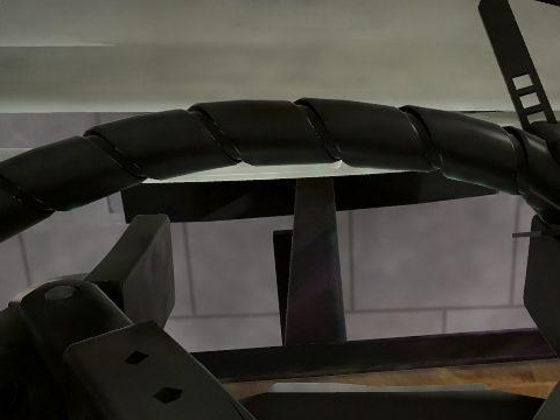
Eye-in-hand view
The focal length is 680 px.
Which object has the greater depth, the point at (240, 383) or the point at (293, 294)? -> point at (293, 294)
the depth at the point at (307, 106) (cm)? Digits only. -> 12.1
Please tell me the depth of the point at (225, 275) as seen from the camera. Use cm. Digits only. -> 129.6
